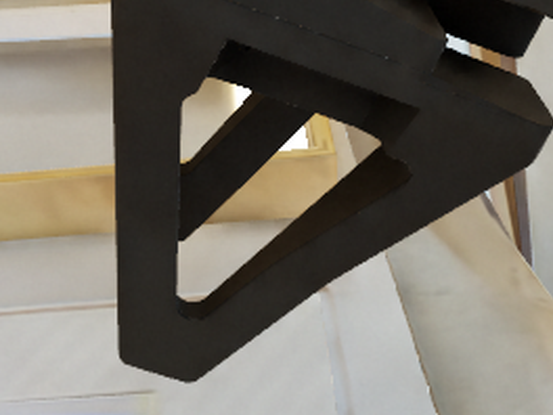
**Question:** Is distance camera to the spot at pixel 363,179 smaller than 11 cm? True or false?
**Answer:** False.

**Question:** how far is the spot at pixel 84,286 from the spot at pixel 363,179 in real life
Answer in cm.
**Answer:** Approximately 16.2 cm.

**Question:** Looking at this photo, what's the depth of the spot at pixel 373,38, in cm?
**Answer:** Approximately 19.1 cm.

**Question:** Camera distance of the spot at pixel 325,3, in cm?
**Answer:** Approximately 18.8 cm.

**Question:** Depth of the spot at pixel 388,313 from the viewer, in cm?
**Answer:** Approximately 34.7 cm.

